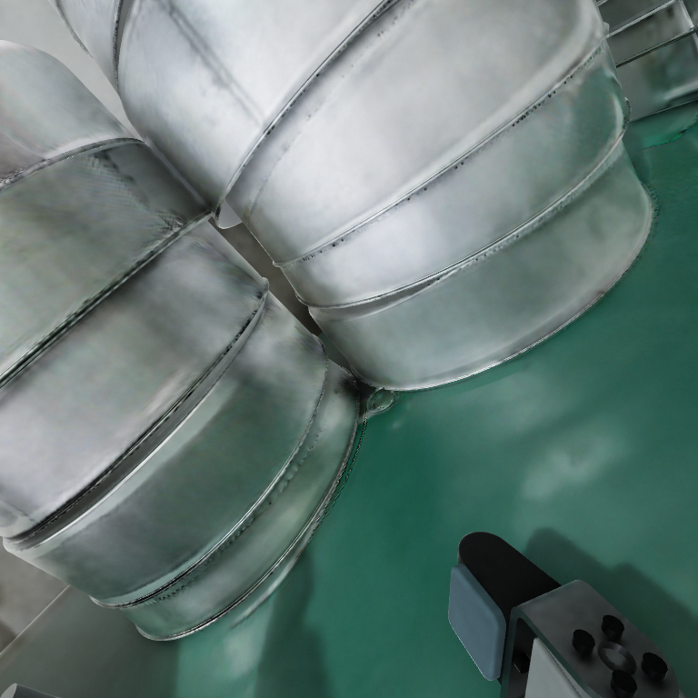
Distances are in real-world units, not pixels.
distance from point x=204, y=26 to point x=301, y=154 is roughly 6.2 centimeters
In this photo, of point x=227, y=606 and point x=301, y=154, the more distant one is point x=227, y=606.
The large silver cylinder at x=454, y=231 is at a depth of 20.3 centimeters.
Seen from the camera, point x=583, y=147 lies at a depth of 20.0 centimeters.
Point x=111, y=222 lies at roughly 18.4 centimeters from the camera.
